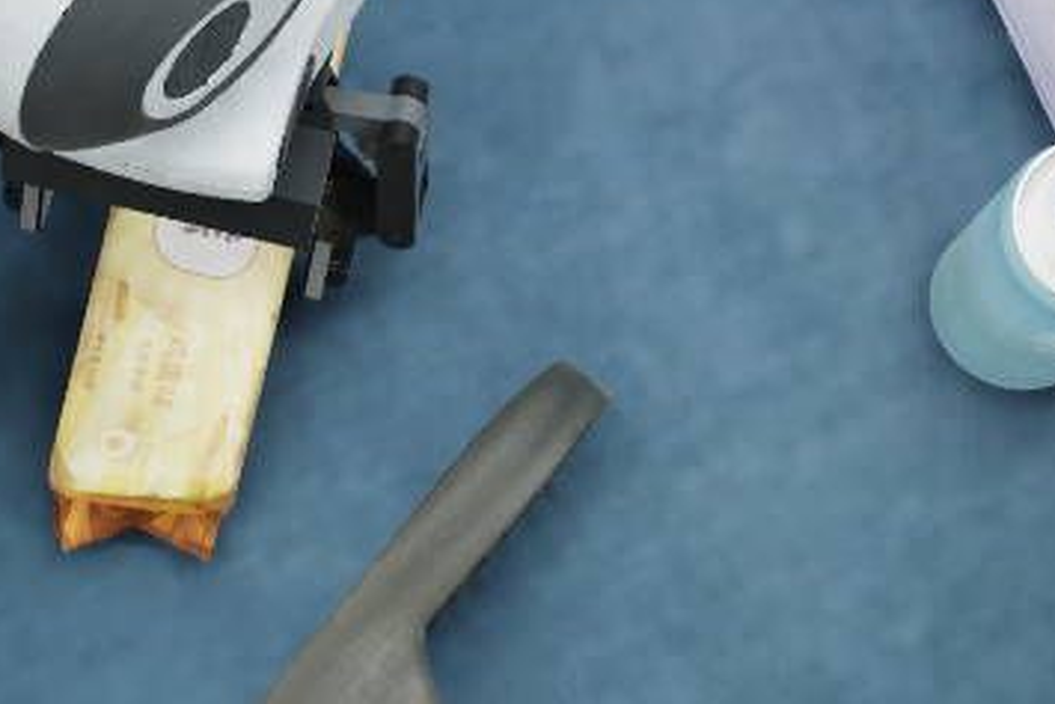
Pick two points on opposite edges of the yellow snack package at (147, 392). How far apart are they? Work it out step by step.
Physical size ≈ 5.9 cm
Endpoints: (71, 374), (252, 417)
Size in pixels = √((252 - 71)² + (417 - 374)²) = 186 px
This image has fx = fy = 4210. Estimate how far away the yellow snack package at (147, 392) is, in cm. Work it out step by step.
Depth = focal length × physical size / size in pixels = 4210 × 5.9 / 186 = 133.5 cm
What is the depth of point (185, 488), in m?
1.317
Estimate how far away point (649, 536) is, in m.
1.348
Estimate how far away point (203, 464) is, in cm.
131.8
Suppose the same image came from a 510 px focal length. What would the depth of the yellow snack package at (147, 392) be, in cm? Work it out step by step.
Depth = focal length × physical size / size in pixels = 510 × 5.9 / 186 = 16.2 cm
